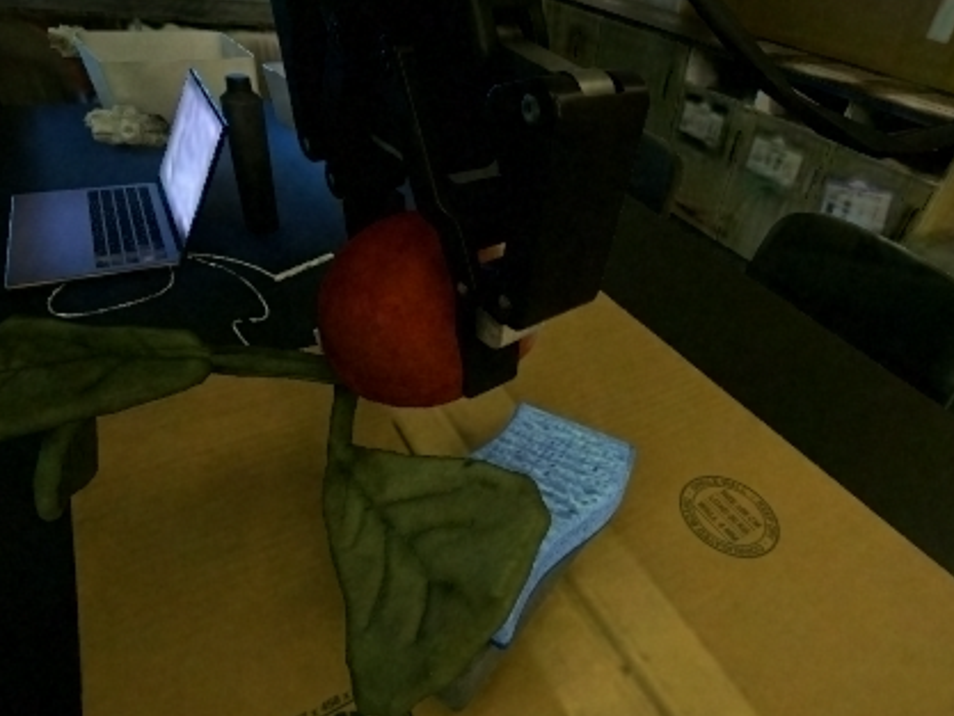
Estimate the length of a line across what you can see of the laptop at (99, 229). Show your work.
True size ≈ 35.2 cm
Opposite edges: (13, 292), (224, 139)
Size in pixels = √((224 - 13)² + (292 - 139)²) = 261 px
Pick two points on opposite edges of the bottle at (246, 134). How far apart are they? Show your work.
True size ≈ 24.5 cm
Opposite edges: (236, 73), (263, 232)
Size in pixels = √((263 - 236)² + (232 - 73)²) = 161 px
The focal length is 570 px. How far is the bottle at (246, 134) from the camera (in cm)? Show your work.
Depth = focal length · true size / size in pixels = 570 · 24.5 / 161 = 86.7 cm
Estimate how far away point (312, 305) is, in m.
0.853
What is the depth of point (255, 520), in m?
0.267
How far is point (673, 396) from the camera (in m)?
0.375
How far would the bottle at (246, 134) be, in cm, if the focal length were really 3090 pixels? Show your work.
Depth = focal length · true size / size in pixels = 3090 · 24.5 / 161 = 470.2 cm
